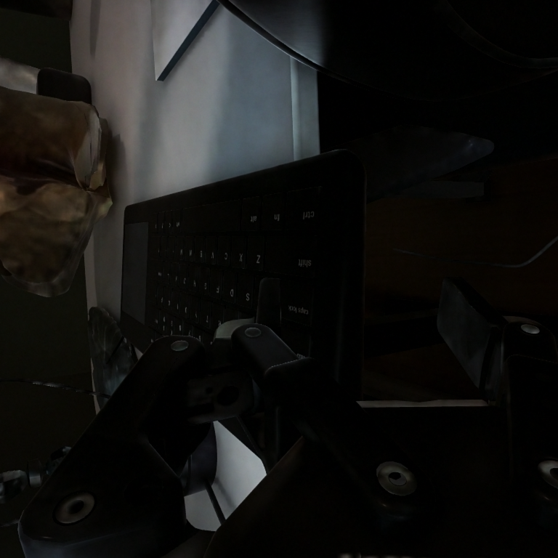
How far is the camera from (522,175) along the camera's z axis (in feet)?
2.84

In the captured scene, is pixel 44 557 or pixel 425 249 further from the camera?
pixel 425 249

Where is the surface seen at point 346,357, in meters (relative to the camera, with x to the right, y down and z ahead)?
(0.025, 0.029, 0.165)

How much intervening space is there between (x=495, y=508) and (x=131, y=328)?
40.9 centimetres

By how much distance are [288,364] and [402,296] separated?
1098mm

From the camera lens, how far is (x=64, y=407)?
1.12 meters

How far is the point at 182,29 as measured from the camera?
0.31 meters

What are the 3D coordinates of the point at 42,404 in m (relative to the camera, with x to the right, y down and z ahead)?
(-0.606, 0.321, 1.151)

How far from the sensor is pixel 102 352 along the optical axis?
62.2 centimetres

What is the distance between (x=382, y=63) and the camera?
7.90 inches

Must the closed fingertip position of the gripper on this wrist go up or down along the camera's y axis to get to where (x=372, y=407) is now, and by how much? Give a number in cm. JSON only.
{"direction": "down", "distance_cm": 1.9}

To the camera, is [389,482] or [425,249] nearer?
[389,482]

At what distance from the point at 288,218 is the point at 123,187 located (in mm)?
399

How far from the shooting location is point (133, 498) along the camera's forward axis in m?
0.07

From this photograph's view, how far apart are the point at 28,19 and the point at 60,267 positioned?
4.148 feet

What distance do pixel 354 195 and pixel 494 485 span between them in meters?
0.11

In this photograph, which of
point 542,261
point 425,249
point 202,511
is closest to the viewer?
point 202,511

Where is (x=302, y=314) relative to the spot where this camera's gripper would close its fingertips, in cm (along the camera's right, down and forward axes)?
(-2.0, 0.6, 1.0)

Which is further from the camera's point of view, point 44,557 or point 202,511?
point 202,511

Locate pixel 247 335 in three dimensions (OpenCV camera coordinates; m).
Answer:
(-0.008, 0.015, 0.117)

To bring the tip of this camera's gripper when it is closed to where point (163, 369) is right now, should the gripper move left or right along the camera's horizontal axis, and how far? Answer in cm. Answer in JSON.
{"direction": "left", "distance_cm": 5.6}

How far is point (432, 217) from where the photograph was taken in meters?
1.05

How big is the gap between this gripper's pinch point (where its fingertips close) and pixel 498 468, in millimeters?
94

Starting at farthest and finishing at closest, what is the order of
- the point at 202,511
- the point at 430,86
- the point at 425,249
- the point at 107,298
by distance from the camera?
the point at 425,249, the point at 107,298, the point at 202,511, the point at 430,86

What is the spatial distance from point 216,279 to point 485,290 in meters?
0.84

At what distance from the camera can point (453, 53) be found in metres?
0.20

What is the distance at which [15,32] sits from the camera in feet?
4.40
